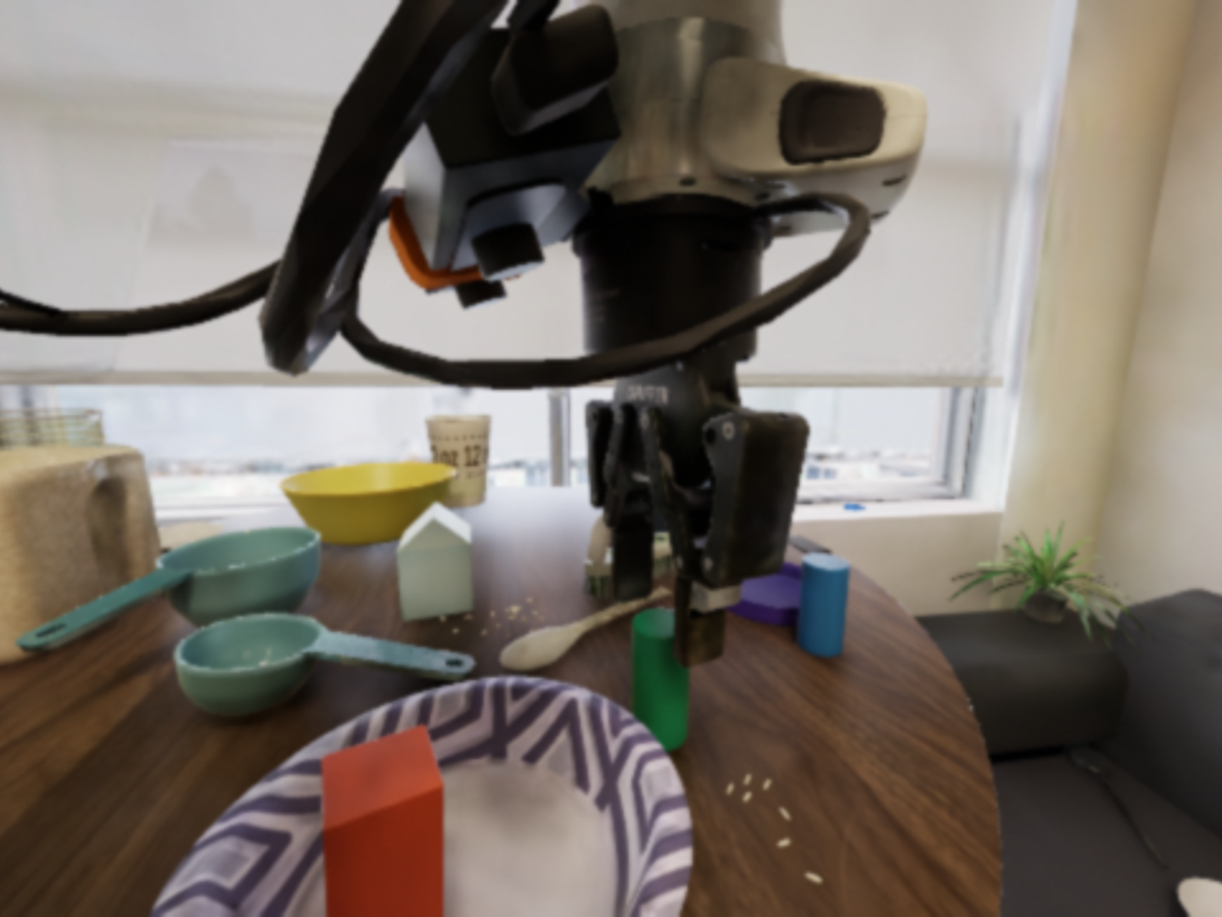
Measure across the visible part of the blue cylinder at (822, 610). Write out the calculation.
Real size ≈ 6.7 cm
Endpoints: (818, 657), (827, 553)
Size in pixels = sqrt((827 - 818)^2 + (657 - 553)^2) = 104 px
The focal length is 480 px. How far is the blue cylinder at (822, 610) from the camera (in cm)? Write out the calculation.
Depth = focal length * real size / size in pixels = 480 * 6.7 / 104 = 30.9 cm
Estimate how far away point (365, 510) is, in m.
0.479
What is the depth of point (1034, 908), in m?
0.807
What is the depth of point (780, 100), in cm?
15.1
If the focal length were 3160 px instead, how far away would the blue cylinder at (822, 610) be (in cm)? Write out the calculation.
Depth = focal length * real size / size in pixels = 3160 * 6.7 / 104 = 203.6 cm
